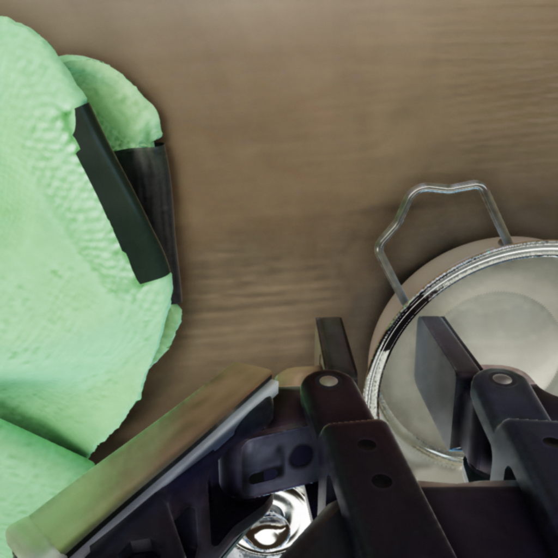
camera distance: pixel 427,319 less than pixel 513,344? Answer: yep
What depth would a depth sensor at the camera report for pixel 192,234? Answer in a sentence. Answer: It's roughly 18.9 cm from the lens.
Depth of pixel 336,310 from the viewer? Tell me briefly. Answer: Looks like 19.8 cm.
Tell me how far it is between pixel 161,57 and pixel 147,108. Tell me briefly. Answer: 1.7 cm
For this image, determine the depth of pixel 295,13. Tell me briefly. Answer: About 16.8 cm.
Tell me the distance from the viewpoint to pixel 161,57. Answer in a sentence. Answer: The depth is 17.1 cm.
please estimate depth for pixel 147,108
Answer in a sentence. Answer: It's 16.8 cm away.
